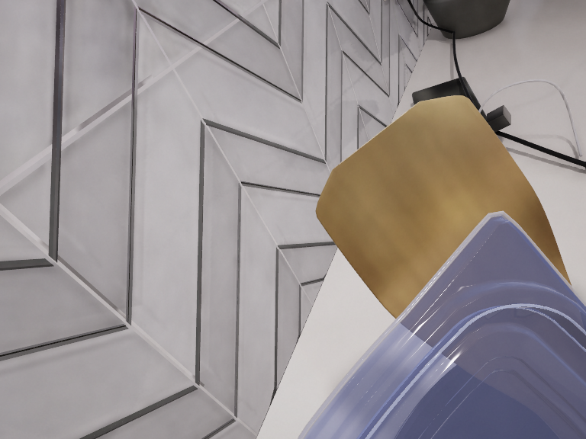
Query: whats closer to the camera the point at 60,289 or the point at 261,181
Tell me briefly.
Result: The point at 60,289, by the look of it.
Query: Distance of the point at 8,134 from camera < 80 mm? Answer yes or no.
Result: No.
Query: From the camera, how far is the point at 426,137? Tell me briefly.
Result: 105 mm, roughly.
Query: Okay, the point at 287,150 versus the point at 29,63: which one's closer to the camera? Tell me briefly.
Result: The point at 29,63 is the nearer one.
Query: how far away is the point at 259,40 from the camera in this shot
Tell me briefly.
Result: Roughly 350 mm from the viewpoint.
